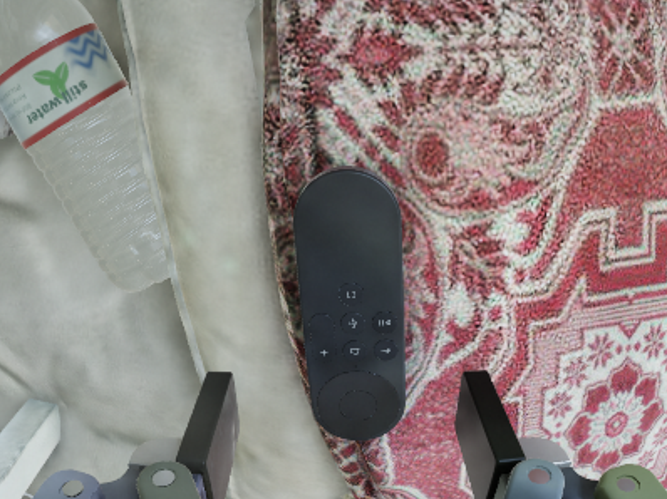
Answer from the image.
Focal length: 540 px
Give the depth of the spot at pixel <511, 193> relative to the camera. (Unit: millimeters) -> Roughly 191 mm from the viewpoint.
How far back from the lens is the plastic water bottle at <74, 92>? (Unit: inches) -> 9.1 in.
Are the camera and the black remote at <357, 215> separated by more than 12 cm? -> Yes.
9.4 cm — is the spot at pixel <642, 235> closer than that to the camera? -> No.
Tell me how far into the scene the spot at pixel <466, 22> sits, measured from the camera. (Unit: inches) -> About 6.8 in from the camera.
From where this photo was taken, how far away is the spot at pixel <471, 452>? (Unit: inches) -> Maybe 5.1 in.
